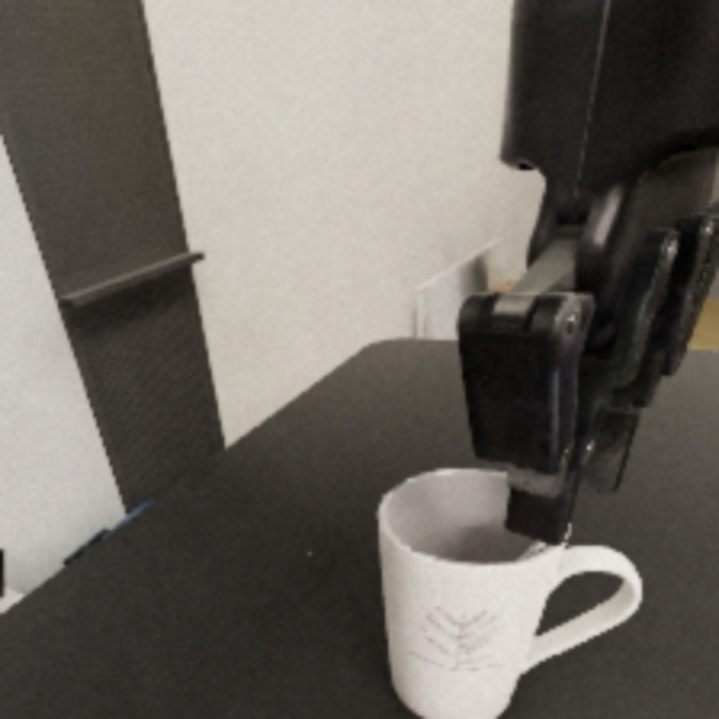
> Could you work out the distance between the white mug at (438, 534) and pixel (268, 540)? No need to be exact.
I'd say 19 cm.
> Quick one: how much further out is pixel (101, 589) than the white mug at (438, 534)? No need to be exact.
Pixel (101, 589) is 7 cm farther back.
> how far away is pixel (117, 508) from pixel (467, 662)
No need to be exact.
Close to 88 cm.
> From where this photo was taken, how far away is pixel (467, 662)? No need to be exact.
About 25 cm from the camera.
